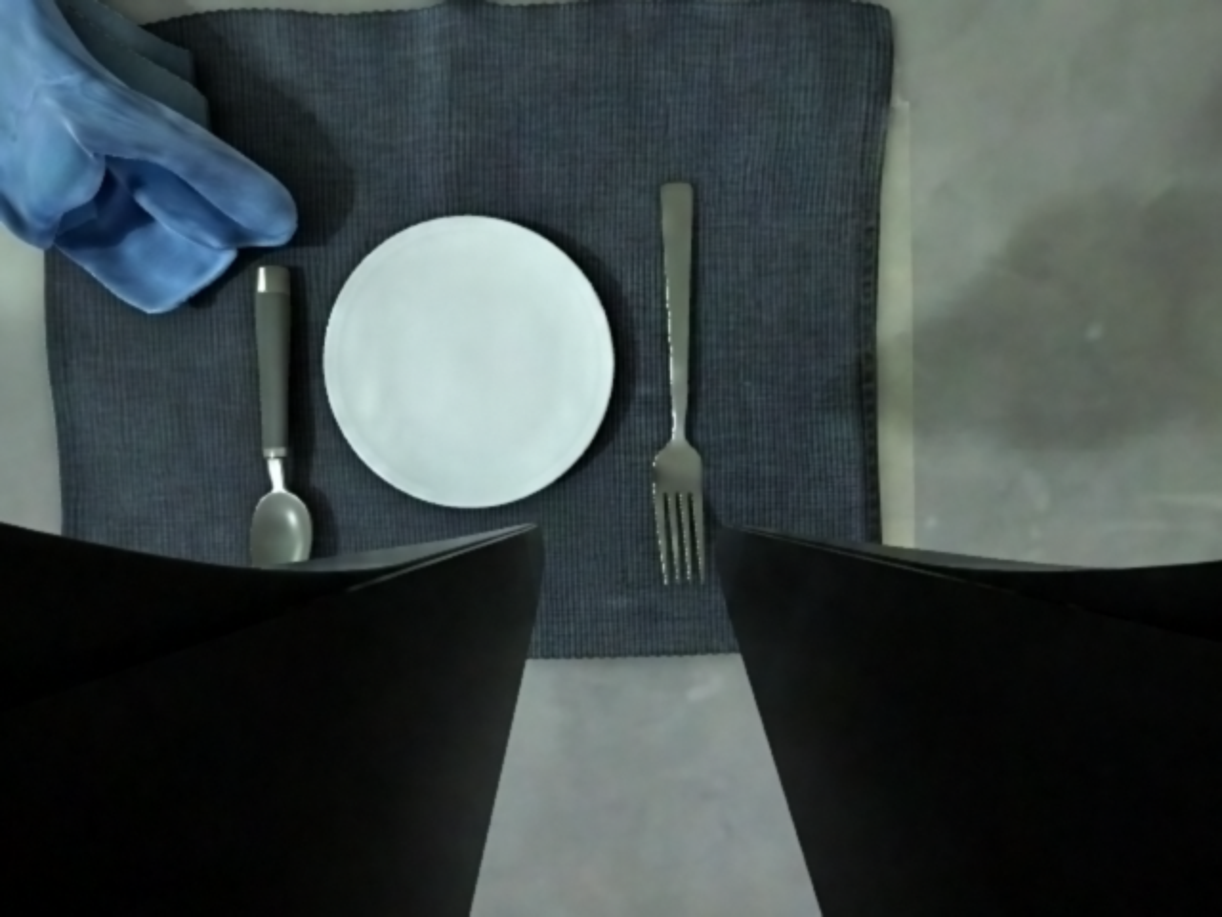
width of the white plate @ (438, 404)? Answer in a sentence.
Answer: The real width of the white plate @ (438, 404) is roughly 5.5in.
